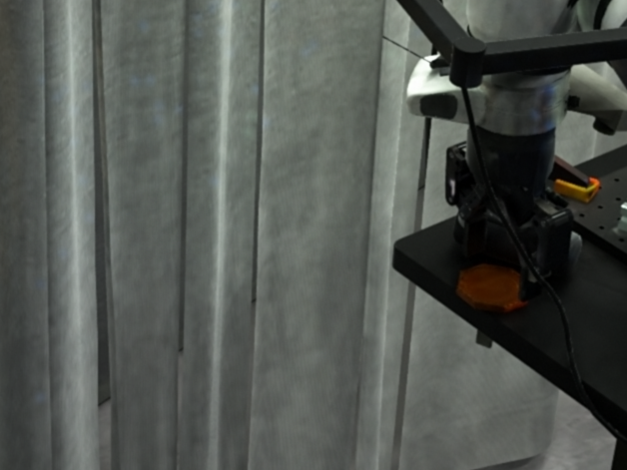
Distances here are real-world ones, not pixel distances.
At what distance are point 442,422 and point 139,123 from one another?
3.127ft

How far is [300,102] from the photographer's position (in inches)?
76.73

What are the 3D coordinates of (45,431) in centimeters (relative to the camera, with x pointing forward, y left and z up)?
(164.5, 24.9, -18.3)

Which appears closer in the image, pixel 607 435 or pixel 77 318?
pixel 77 318

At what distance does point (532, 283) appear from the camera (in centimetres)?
153.9

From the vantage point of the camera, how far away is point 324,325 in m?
2.15

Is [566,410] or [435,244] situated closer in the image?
[435,244]

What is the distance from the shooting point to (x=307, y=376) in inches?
86.00

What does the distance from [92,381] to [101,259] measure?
130.6 cm

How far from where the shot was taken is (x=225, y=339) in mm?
2024

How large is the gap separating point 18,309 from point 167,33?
30.4 centimetres

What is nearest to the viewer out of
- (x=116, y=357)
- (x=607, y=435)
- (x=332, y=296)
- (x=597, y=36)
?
(x=597, y=36)

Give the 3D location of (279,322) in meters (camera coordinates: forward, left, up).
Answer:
(2.116, 0.041, -0.105)

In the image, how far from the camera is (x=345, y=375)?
2204 millimetres

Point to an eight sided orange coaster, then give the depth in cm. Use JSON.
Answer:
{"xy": [473, 289], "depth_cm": 158.5}

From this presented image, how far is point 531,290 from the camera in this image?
60.76 inches

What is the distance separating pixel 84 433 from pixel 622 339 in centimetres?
55.6

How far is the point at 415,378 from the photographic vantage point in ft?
7.97
